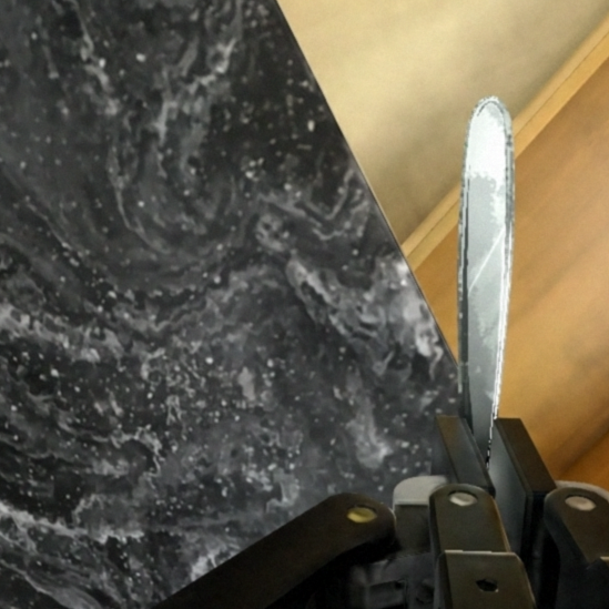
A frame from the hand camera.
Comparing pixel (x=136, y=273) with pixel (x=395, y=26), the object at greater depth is pixel (x=395, y=26).
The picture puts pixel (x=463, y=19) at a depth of 33.9 cm.
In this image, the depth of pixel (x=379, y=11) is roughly 34.2 cm.
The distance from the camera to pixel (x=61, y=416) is 23.3 cm.
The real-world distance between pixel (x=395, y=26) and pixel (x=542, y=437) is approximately 22.6 cm.
